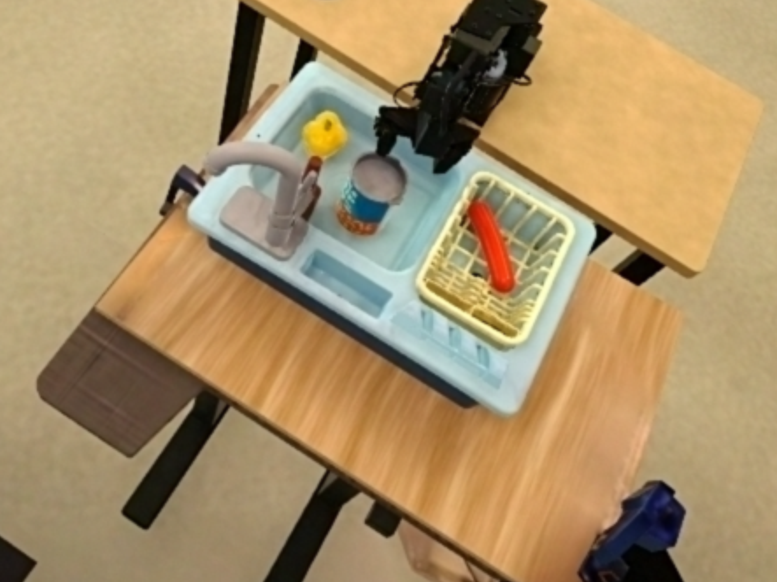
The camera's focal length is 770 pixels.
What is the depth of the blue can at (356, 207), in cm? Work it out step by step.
Actual size ≈ 6.0 cm
Opposite edges: (340, 196), (383, 226)
Size in pixels = √((383 - 340)² + (226 - 196)²) = 52 px
Depth = focal length × actual size / size in pixels = 770 × 6.0 / 52 = 88.8 cm
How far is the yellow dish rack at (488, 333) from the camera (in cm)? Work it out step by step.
Actual size ≈ 13.0 cm
Opposite edges: (442, 232), (548, 291)
Size in pixels = √((548 - 442)² + (291 - 232)²) = 121 px
Depth = focal length × actual size / size in pixels = 770 × 13.0 / 121 = 82.7 cm
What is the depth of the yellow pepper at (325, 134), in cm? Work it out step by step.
Actual size ≈ 5.2 cm
Opposite edges: (305, 148), (340, 124)
Size in pixels = √((340 - 305)² + (148 - 124)²) = 42 px
Depth = focal length × actual size / size in pixels = 770 × 5.2 / 42 = 95.3 cm
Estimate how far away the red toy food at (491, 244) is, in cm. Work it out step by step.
Actual size ≈ 11.4 cm
Opposite edges: (476, 201), (508, 292)
Size in pixels = √((508 - 476)² + (292 - 201)²) = 96 px
Depth = focal length × actual size / size in pixels = 770 × 11.4 / 96 = 91.4 cm
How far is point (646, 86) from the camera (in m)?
1.184
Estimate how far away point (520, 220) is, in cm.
90.9
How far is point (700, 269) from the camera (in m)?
1.031
